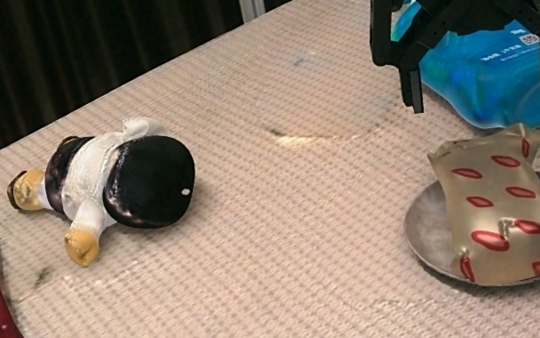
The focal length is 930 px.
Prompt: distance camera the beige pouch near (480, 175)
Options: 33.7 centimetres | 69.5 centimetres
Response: 69.5 centimetres

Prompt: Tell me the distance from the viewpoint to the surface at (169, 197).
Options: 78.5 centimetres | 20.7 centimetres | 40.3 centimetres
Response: 78.5 centimetres

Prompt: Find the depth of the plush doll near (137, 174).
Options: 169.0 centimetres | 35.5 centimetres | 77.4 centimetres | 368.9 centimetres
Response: 77.4 centimetres

